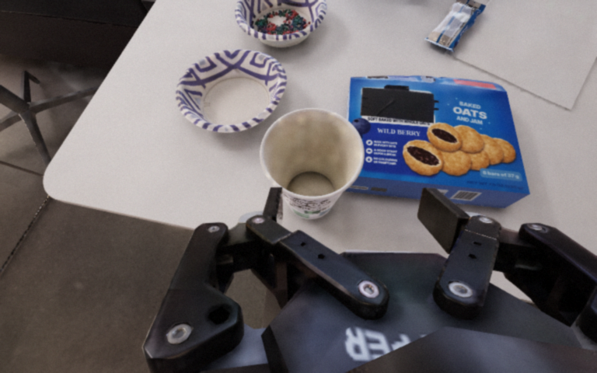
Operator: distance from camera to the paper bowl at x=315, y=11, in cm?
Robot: 42.4 cm
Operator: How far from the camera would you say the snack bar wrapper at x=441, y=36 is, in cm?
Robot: 40.0 cm
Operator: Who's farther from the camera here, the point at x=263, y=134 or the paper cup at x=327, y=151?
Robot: the point at x=263, y=134
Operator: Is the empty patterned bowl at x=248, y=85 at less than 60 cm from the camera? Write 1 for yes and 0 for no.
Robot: 1
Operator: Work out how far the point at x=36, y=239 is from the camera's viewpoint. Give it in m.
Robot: 1.095 m
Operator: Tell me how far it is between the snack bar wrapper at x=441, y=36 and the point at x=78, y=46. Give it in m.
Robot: 1.592 m
